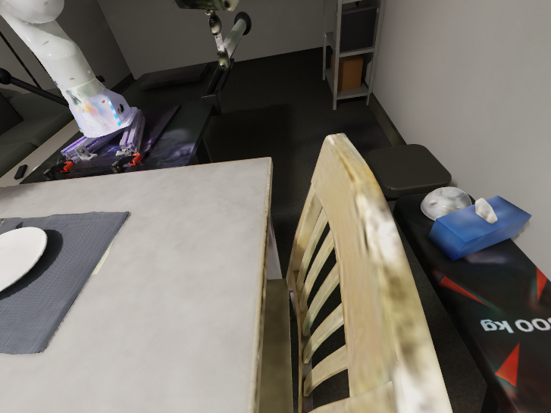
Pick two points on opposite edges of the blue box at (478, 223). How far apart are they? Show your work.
Actual size ≈ 13.3 cm
Edge pixels: (470, 205), (488, 246)
Apparent size = √((488 - 470)² + (246 - 205)²) = 45 px
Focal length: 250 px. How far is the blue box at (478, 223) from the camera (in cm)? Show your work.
Depth = focal length · actual size / apparent size = 250 · 13.3 / 45 = 73.9 cm
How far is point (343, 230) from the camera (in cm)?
35.8
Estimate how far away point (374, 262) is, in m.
0.262
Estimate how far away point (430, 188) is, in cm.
101.2
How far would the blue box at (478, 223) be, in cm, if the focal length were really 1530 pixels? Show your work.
Depth = focal length · actual size / apparent size = 1530 · 13.3 / 45 = 452.2 cm
